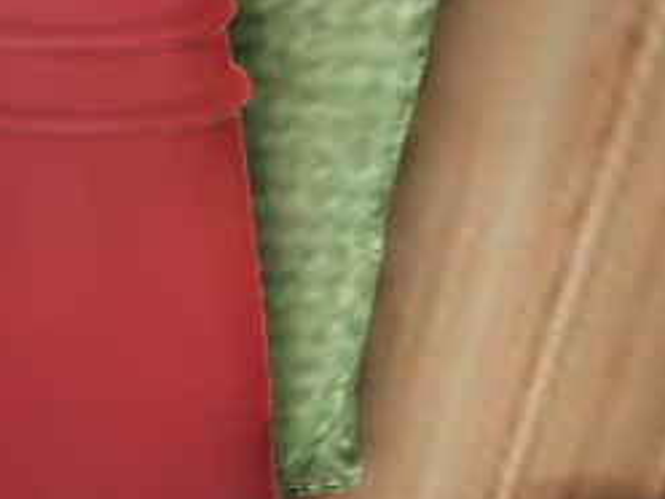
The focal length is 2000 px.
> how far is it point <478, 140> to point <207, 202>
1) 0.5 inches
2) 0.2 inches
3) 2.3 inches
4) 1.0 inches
4) 1.0 inches
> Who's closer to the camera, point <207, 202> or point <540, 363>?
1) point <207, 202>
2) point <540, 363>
1) point <207, 202>
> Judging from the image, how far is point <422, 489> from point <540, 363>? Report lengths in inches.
0.6 inches
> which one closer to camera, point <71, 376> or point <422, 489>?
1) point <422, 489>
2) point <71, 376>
2) point <71, 376>
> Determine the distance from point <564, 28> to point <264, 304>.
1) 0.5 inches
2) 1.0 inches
2) 1.0 inches
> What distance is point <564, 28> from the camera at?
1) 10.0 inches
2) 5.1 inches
2) 5.1 inches
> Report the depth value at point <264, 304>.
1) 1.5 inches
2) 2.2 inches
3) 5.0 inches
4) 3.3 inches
3) 5.0 inches
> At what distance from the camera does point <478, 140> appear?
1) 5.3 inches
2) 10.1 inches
1) 5.3 inches
